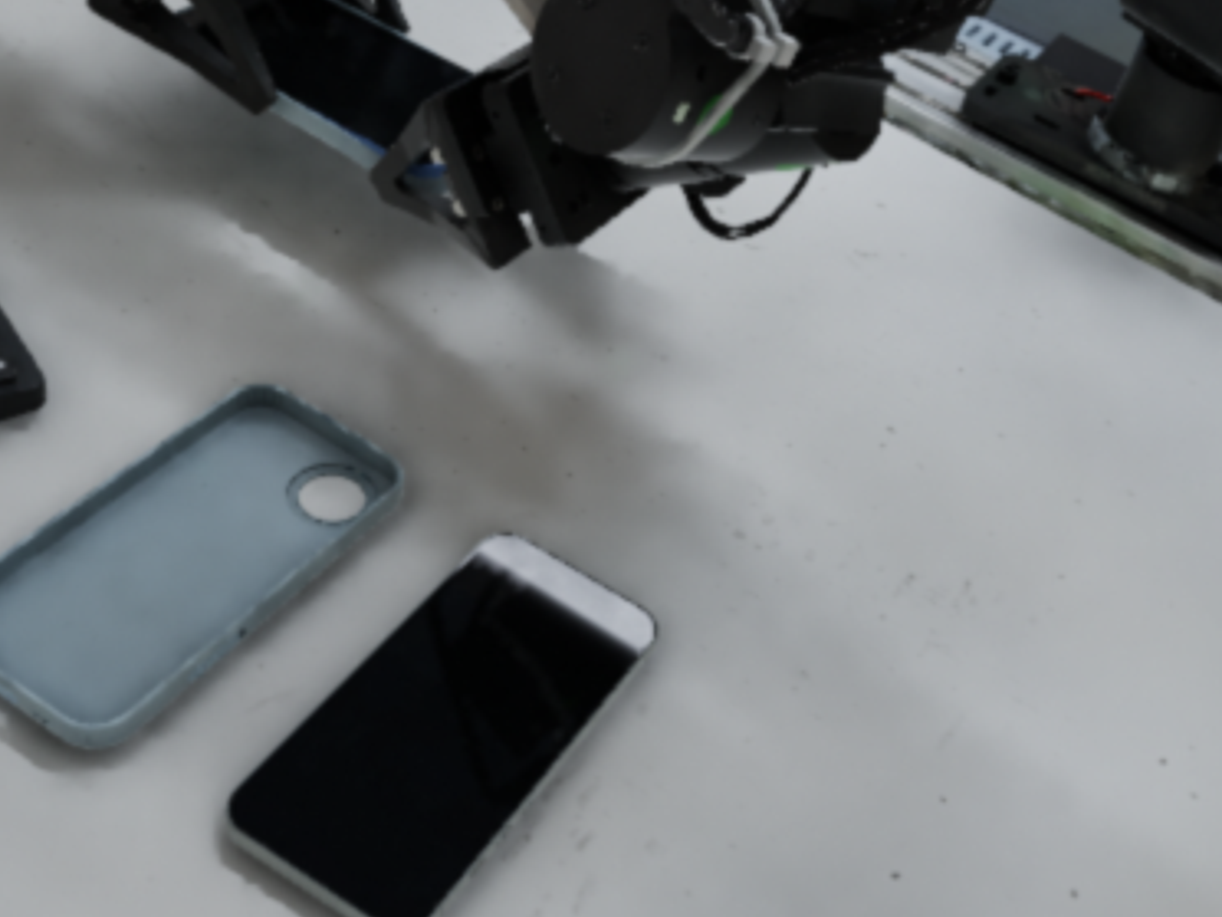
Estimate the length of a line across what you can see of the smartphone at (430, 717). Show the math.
True span ≈ 7.3 cm
Opposite edges: (361, 662), (535, 801)
Apparent span = sqrt((535 - 361)^2 + (801 - 662)^2) = 223 px
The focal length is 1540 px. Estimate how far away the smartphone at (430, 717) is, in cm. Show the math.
Depth = focal length * true span / apparent span = 1540 * 7.3 / 223 = 50.4 cm
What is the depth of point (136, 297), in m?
0.593
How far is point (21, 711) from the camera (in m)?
0.463
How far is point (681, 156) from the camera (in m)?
0.477
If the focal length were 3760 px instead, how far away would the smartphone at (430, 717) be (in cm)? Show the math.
Depth = focal length * true span / apparent span = 3760 * 7.3 / 223 = 123.1 cm
